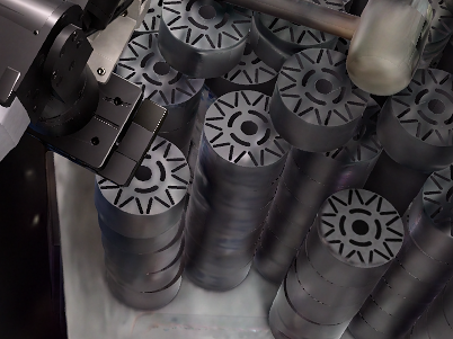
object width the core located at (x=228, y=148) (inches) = 2.9
